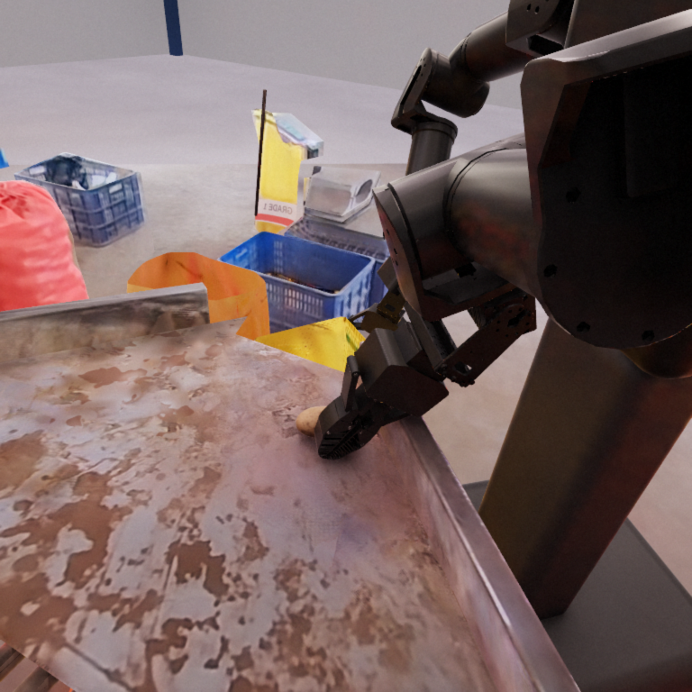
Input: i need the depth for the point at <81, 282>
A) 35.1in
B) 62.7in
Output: B
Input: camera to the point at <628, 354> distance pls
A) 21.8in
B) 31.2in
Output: A
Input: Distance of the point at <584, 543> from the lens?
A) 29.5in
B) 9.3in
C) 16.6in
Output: A
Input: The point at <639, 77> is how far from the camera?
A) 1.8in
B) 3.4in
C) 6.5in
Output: C
